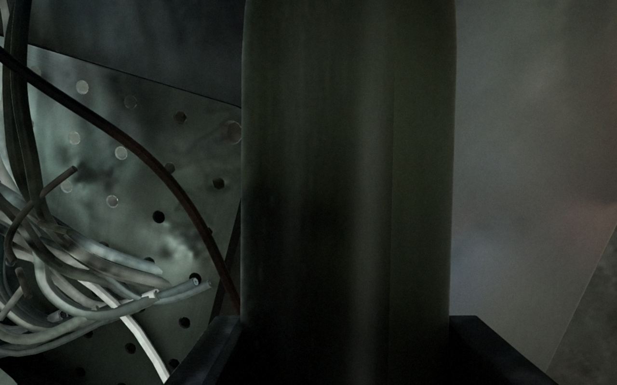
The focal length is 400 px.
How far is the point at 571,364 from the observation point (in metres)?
1.15

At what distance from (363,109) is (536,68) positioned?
15.8 centimetres

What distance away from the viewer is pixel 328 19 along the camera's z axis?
5.6cm

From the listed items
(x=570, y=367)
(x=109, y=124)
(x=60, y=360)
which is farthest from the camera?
(x=570, y=367)

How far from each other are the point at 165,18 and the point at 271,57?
0.538ft

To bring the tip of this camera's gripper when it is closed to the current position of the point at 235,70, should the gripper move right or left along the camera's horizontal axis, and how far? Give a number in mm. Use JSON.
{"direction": "left", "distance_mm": 42}

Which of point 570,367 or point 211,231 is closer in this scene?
point 211,231

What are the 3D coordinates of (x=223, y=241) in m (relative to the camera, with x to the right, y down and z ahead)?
(-0.042, 0.024, 0.195)

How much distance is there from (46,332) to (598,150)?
0.902 feet

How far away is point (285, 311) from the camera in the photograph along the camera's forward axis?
0.06m

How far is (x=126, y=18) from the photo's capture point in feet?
0.65

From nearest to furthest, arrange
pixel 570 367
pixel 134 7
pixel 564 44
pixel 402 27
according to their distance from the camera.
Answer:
1. pixel 402 27
2. pixel 564 44
3. pixel 134 7
4. pixel 570 367

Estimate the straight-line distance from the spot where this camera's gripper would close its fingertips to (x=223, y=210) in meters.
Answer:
0.12

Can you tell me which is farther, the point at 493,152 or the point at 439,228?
the point at 493,152

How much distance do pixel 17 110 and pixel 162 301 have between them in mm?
106

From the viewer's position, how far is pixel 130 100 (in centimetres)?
19.3

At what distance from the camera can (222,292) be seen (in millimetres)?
212

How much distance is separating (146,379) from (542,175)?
22.5 centimetres

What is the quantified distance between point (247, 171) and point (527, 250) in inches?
6.75

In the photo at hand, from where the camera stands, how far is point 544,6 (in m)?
0.17

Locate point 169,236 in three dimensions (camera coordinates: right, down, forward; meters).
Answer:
(-0.069, 0.022, 0.198)

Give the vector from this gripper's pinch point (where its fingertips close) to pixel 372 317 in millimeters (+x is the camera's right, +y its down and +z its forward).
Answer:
(3, -17, -23)

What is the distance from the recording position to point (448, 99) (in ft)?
0.21

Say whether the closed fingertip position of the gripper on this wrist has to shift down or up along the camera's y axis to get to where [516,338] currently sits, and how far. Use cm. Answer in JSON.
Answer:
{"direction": "down", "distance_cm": 3.7}

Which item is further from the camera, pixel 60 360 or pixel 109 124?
pixel 60 360

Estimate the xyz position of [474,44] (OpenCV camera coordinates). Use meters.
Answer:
(0.074, -0.066, 0.178)

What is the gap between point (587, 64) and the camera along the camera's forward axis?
0.17m
